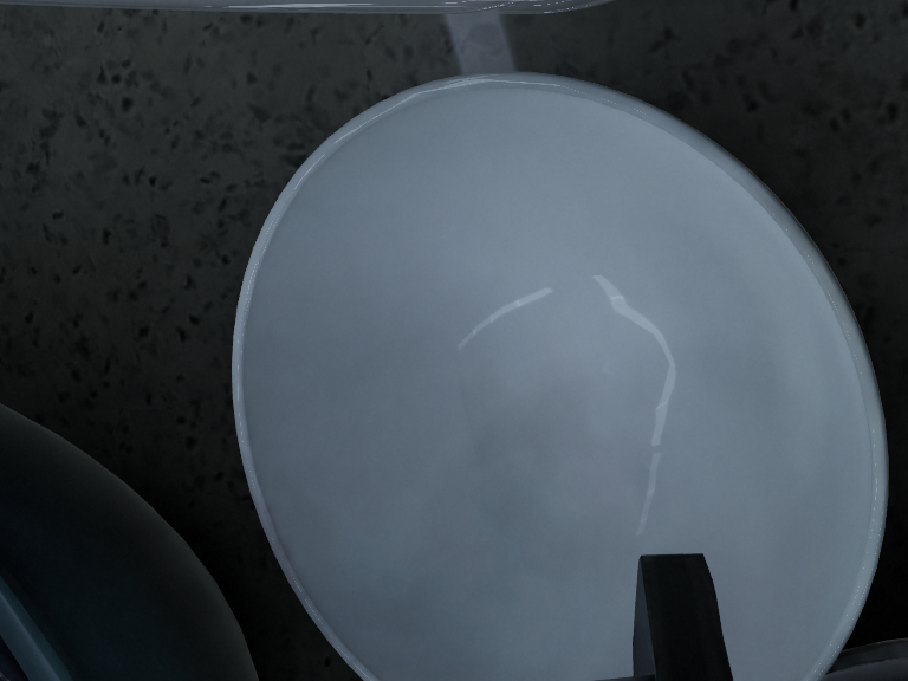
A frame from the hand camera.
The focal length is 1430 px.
1. Is point column 105, row 428 inside 5.9 inches of the manipulator's finger tips? (Y/N)
N
2. How far must the end effector move forward until its tips are level with point column 374, row 215? In inches, please.
5.0 inches
3. Before grasping point column 374, row 215, what lateral and vertical alignment move is needed? In inches, please.
2.7 inches left, 1.1 inches up
4. With respect to the gripper, is point column 408, row 207 located on the left or on the right?
left
